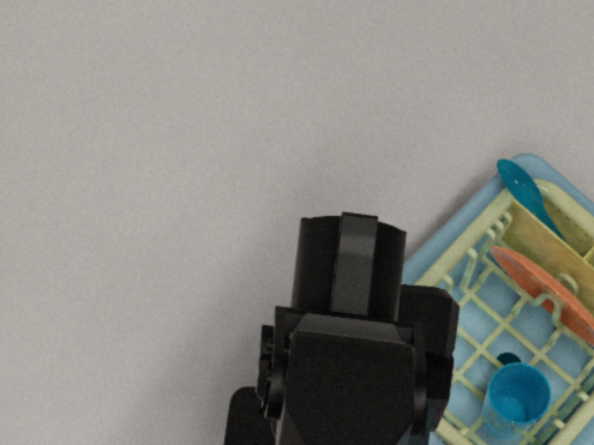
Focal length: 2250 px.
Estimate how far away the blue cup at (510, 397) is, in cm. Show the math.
True size ≈ 4.0 cm
Edge pixels: (490, 378), (535, 422)
Apparent size = √((535 - 490)² + (422 - 378)²) = 63 px
Depth = focal length × true size / apparent size = 2250 × 4.0 / 63 = 142.9 cm
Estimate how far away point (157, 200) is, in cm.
153.0
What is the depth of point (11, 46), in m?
1.55
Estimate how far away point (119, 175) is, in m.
1.53
